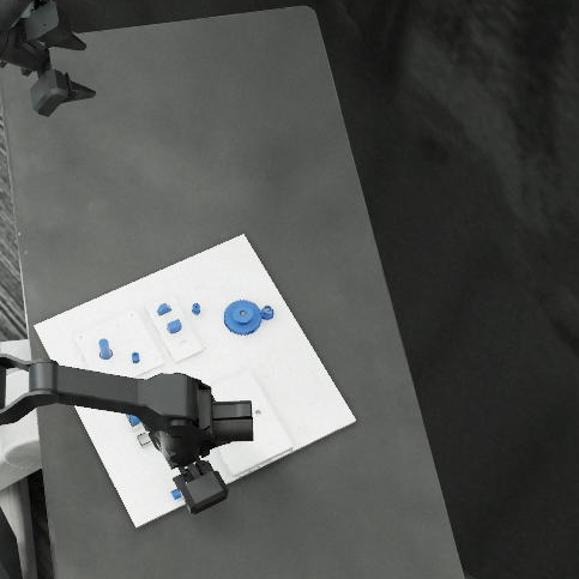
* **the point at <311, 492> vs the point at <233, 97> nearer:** the point at <311, 492>
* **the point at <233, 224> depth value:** 2.1 metres
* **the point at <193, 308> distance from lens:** 2.0 metres
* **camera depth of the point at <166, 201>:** 2.1 metres
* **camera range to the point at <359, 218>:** 2.1 metres
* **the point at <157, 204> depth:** 2.1 metres
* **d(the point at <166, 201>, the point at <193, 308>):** 0.2 metres
